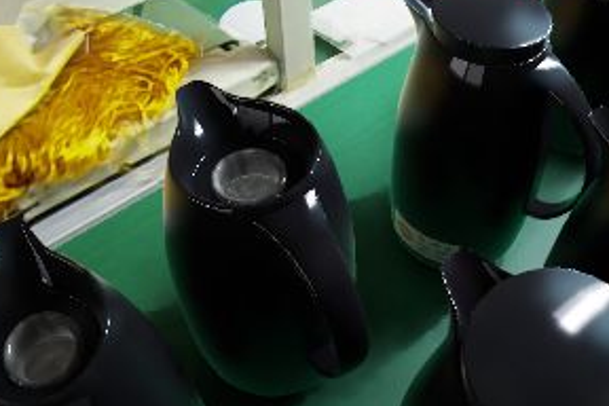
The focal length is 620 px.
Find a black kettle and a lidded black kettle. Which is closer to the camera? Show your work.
Black kettle: at (261, 322), depth ≈ 32.8 cm
Lidded black kettle: at (438, 176), depth ≈ 40.4 cm
Depths: 32.8 < 40.4
Closer to the camera: black kettle
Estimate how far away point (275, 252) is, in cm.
30.1
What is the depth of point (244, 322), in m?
0.33
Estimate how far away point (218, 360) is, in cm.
38.0
